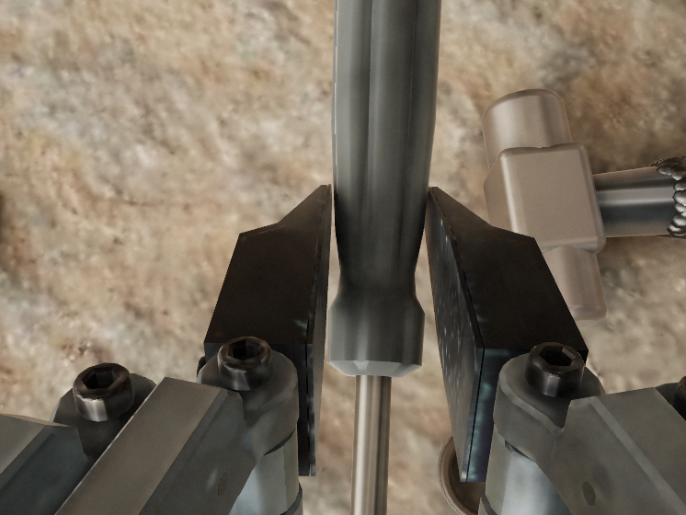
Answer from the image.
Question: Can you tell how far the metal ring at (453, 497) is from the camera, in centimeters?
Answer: approximately 21.1 centimeters

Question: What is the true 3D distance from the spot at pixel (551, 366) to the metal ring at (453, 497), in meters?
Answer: approximately 0.162 meters

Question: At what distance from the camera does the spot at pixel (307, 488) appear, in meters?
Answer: approximately 0.220 meters

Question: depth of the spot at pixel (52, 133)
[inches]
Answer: approximately 9.9 inches

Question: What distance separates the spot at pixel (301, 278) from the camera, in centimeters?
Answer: approximately 8.5 centimeters

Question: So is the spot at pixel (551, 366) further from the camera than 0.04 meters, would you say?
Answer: yep

